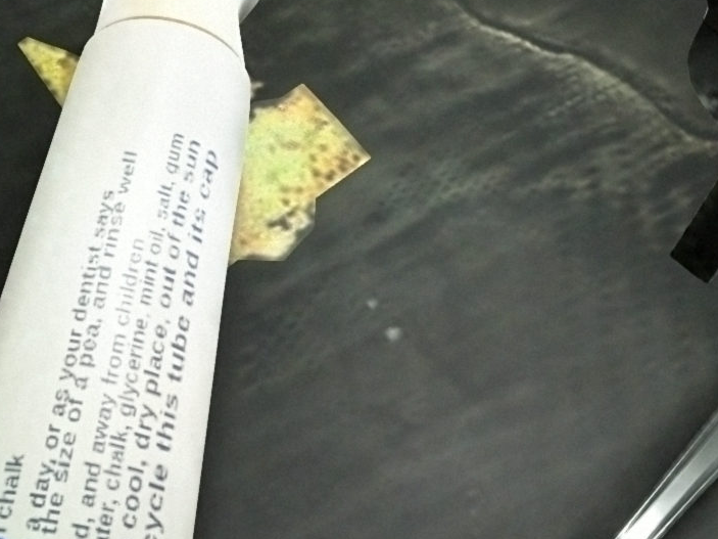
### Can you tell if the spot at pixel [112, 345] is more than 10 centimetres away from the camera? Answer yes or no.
yes

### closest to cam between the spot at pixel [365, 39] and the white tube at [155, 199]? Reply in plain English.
Of the spot at pixel [365, 39] and the white tube at [155, 199], the one in front from the camera's view is the white tube at [155, 199].

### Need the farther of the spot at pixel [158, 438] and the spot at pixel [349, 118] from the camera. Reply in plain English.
Of the spot at pixel [158, 438] and the spot at pixel [349, 118], the camera is farther from the spot at pixel [349, 118].

